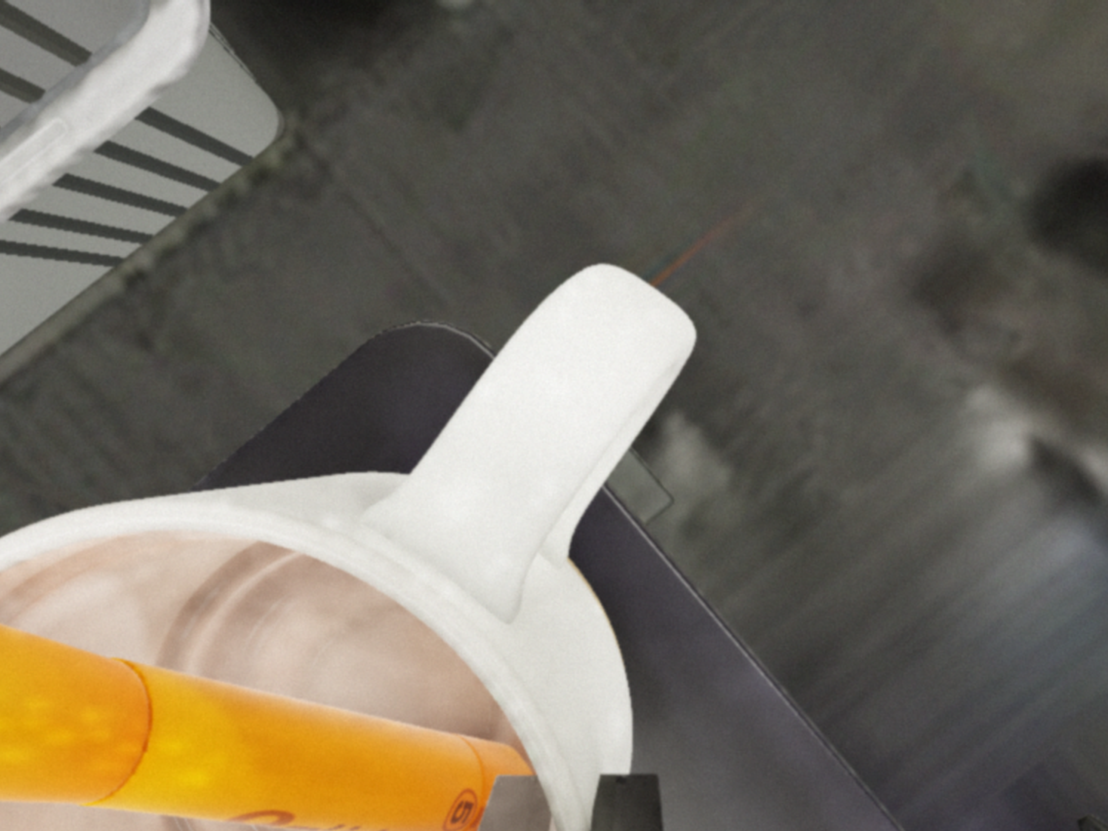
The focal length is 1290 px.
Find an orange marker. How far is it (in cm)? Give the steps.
Pixel: (415, 771)
Opposite edges: (297, 829), (324, 705)
Size in the image = √((324 − 297)² + (829 − 705)²) = 127 px
True size ≈ 1.7 cm
Distance = focal length × true size ÷ size in the image = 1290 × 1.7 ÷ 127 = 17.3 cm
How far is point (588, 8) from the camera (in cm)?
101.7
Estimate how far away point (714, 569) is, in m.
1.039
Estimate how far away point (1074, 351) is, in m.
1.029
